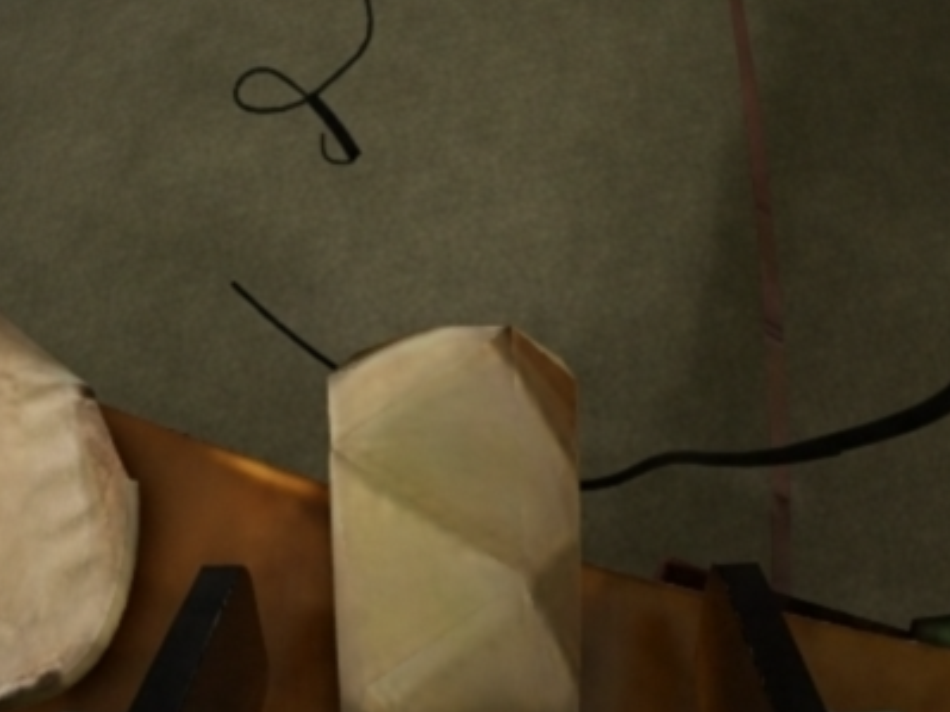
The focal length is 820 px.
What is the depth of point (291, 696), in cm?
12.0
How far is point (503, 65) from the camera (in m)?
1.134
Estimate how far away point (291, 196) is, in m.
1.056
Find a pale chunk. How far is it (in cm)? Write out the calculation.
Location: (408, 546)
Edge pixels: (333, 592), (580, 589)
Apparent size = √((580 − 333)² + (592 − 589)²) = 247 px
Real size ≈ 3.3 cm
Depth = focal length × real size ÷ apparent size = 820 × 3.3 ÷ 247 = 11.0 cm
